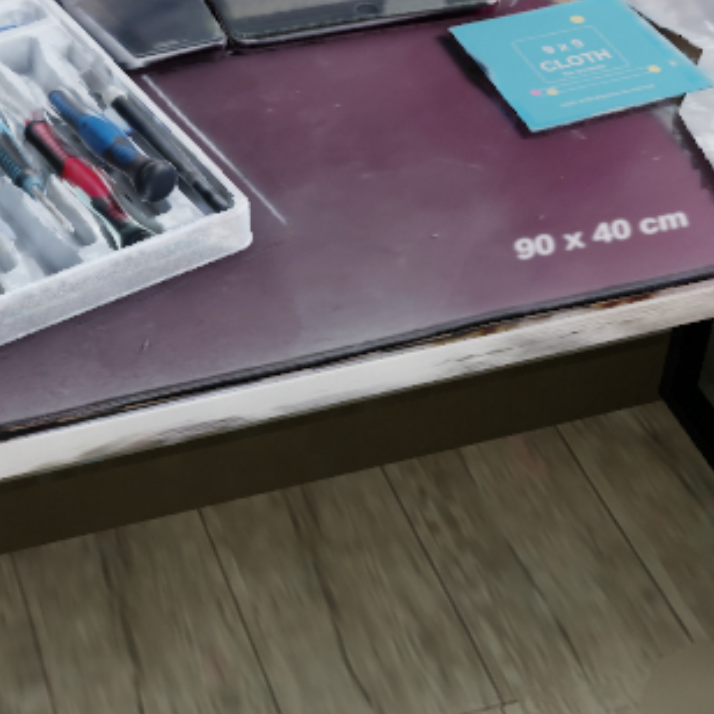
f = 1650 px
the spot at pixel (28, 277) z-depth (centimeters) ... 63.8
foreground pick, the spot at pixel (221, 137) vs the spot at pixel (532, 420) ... spot at pixel (221, 137)
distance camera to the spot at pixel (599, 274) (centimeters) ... 67.9
